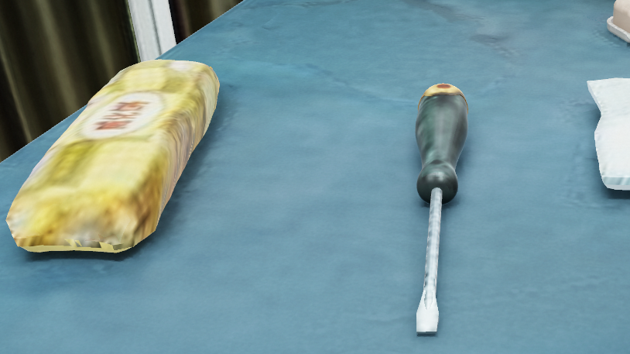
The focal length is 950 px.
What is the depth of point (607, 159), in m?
0.478
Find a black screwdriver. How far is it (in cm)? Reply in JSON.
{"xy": [441, 104], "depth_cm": 51.7}
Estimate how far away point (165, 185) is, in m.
0.472
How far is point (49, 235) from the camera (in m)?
0.451
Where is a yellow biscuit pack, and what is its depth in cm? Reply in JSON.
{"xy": [74, 204], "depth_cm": 45.2}
